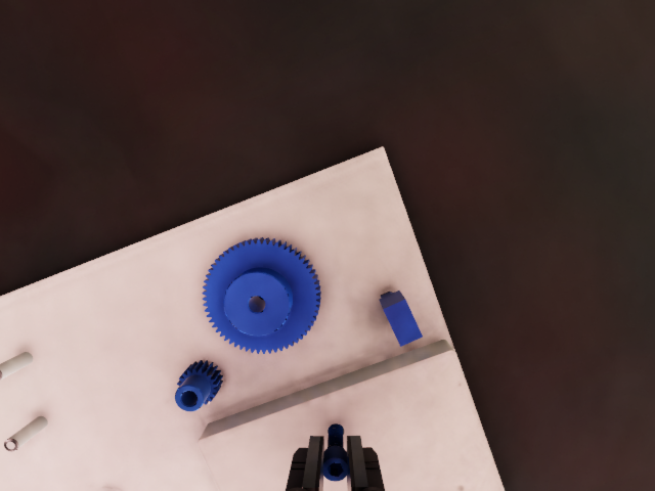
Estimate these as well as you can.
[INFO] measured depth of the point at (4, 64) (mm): 181
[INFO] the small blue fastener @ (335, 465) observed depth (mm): 164
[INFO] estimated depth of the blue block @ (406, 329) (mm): 163
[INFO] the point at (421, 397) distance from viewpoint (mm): 182
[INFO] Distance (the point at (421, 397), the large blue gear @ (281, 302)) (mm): 92
